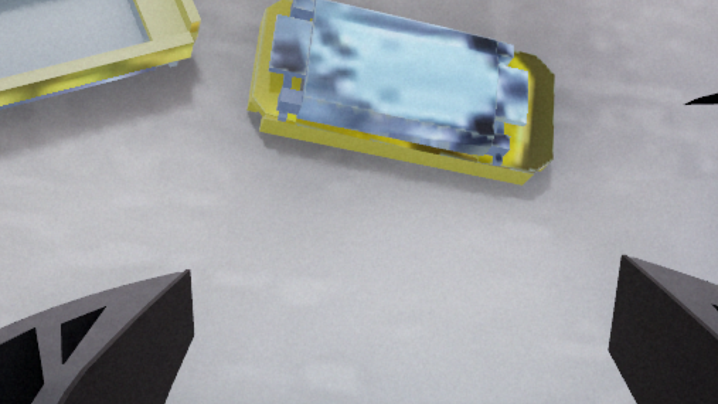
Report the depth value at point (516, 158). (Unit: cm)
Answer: 20.1 cm
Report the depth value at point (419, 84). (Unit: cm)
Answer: 19.5 cm
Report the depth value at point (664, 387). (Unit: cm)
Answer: 12.7 cm
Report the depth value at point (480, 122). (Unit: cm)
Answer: 19.6 cm
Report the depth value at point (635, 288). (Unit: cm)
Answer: 13.5 cm
